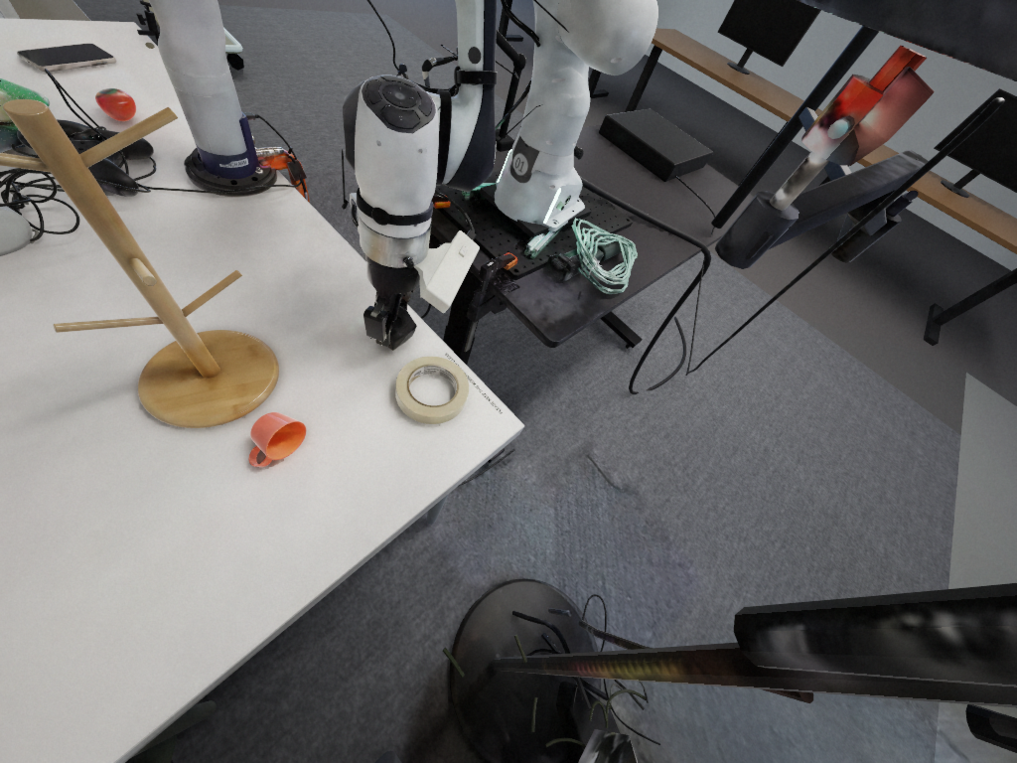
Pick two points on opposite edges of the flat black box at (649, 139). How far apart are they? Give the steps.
Real size ~ 34.2 cm
Endpoints: (612, 114), (694, 170)
Apparent size = sqrt((694 - 612)**2 + (170 - 114)**2) = 99 px
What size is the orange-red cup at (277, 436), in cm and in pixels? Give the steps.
Real size ~ 6.2 cm
Endpoints: (276, 459), (279, 413)
Apparent size = sqrt((279 - 276)**2 + (459 - 413)**2) = 46 px
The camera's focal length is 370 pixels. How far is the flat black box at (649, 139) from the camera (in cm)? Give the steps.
Distance from the camera = focal length * real size / apparent size = 370 * 34.2 / 99 = 127.8 cm
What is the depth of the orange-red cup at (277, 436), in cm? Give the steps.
Distance from the camera = focal length * real size / apparent size = 370 * 6.2 / 46 = 49.9 cm
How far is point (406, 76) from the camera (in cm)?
39.8
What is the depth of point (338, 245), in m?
0.752
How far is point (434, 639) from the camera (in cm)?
103.8
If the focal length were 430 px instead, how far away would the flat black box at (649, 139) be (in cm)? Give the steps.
Distance from the camera = focal length * real size / apparent size = 430 * 34.2 / 99 = 148.5 cm
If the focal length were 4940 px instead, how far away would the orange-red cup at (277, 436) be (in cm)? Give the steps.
Distance from the camera = focal length * real size / apparent size = 4940 * 6.2 / 46 = 665.8 cm
